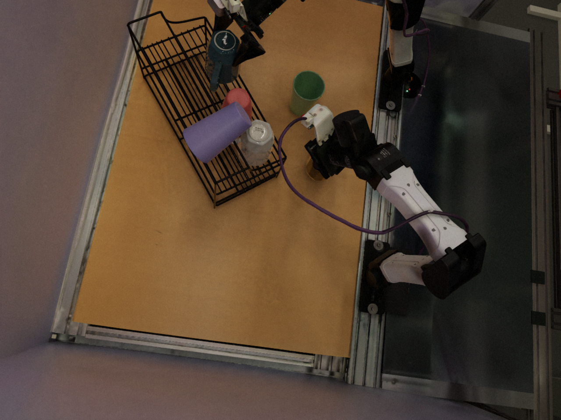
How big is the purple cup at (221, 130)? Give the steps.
True size ≈ 14.3 cm
Opposite edges: (190, 149), (247, 115)
Apparent size = √((247 − 190)² + (149 − 115)²) = 66 px
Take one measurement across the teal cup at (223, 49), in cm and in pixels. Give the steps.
True size ≈ 12.8 cm
Opposite edges: (223, 29), (223, 83)
Apparent size = 83 − 29 = 54 px
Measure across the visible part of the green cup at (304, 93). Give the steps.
True size ≈ 8.4 cm
Opposite edges: (291, 91), (321, 96)
Apparent size = √((321 − 291)² + (96 − 91)²) = 30 px
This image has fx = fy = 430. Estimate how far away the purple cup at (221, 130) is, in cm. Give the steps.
Depth = focal length × true size ÷ apparent size = 430 × 14.3 ÷ 66 = 93.2 cm
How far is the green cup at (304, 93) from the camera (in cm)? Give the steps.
Depth = focal length × true size ÷ apparent size = 430 × 8.4 ÷ 30 = 120.4 cm
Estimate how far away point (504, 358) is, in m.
1.201
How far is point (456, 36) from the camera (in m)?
1.414
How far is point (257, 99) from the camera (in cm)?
125.0
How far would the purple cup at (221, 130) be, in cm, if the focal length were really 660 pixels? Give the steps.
Depth = focal length × true size ÷ apparent size = 660 × 14.3 ÷ 66 = 143.0 cm
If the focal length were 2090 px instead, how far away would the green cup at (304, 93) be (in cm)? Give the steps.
Depth = focal length × true size ÷ apparent size = 2090 × 8.4 ÷ 30 = 585.2 cm
